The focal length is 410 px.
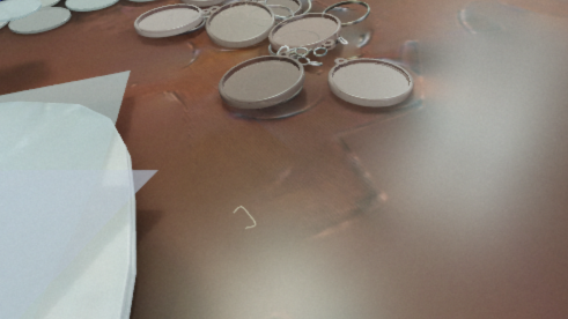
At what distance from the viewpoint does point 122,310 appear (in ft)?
0.379

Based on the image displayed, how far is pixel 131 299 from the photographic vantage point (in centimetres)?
12.3

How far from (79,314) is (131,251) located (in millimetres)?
22

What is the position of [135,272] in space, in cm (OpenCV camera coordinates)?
(-4.5, 3.5, 13.0)

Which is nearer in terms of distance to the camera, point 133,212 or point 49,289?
point 49,289

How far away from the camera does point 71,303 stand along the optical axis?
0.117m

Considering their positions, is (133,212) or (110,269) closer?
(110,269)

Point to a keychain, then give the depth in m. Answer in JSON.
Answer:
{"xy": [317, 30], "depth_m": 0.227}

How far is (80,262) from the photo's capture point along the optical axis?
127mm

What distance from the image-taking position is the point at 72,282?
4.81 inches

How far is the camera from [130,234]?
0.134m

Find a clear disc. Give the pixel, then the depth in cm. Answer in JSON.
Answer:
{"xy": [17, 8], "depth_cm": 28.4}

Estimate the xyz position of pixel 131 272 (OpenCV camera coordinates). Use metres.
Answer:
(-0.046, 0.034, 0.128)

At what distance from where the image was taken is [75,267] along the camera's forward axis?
0.126m

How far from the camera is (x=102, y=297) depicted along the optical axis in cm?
11.8

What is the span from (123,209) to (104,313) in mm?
37
